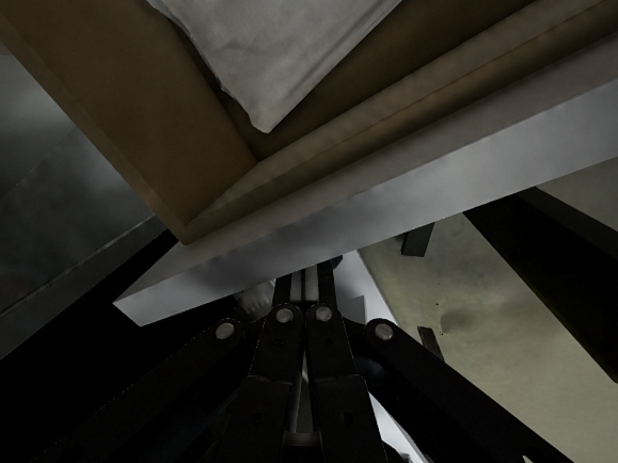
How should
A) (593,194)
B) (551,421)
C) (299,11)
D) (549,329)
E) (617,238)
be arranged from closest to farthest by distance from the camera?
(299,11)
(617,238)
(593,194)
(549,329)
(551,421)

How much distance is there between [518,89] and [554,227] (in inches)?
10.29

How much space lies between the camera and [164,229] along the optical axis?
0.716 feet

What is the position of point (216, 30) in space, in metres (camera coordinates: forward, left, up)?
(0.166, 0.064, 0.138)

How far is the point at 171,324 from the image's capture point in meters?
0.191

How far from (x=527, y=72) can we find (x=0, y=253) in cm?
66.5

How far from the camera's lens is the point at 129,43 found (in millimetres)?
146

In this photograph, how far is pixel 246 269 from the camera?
0.317 feet

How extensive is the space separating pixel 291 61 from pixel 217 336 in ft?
0.592

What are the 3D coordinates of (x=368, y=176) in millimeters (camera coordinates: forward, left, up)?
(81, -20, 18)

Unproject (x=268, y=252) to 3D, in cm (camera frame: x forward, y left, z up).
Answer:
(9.1, 1.5, -0.8)

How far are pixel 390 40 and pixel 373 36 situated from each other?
0.013 m

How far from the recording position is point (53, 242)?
1.206 ft

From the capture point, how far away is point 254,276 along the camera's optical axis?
9.8 centimetres

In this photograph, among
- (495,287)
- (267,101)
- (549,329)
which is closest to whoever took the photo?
(267,101)

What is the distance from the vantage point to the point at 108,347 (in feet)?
0.498

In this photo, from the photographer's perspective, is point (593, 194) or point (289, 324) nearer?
point (289, 324)

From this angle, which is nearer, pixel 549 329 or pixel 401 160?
pixel 401 160

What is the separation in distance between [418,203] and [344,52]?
16.0 centimetres

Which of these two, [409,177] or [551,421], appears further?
[551,421]

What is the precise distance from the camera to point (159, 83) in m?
0.156

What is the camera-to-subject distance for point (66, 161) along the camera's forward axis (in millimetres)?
292

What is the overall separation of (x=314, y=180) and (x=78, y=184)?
355 mm
